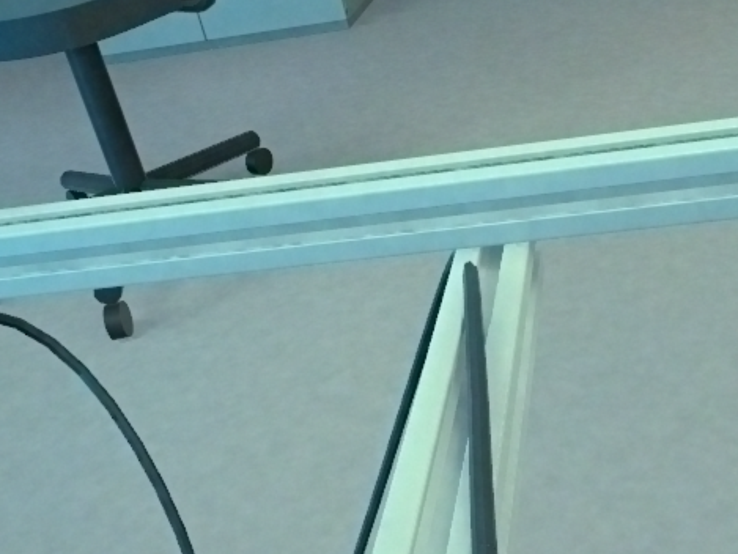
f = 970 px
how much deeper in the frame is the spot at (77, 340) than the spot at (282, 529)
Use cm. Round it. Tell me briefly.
50cm.

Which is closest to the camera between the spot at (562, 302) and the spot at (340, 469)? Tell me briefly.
The spot at (340, 469) is the nearer one.

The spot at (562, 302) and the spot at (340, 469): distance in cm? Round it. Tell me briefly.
Just about 40cm.

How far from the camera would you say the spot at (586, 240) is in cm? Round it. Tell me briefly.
That's 146cm.

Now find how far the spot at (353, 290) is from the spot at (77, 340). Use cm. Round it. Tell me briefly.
Somewhere around 43cm.

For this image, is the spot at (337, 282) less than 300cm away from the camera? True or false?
true

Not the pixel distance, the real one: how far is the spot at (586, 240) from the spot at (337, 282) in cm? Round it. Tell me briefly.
roughly 39cm

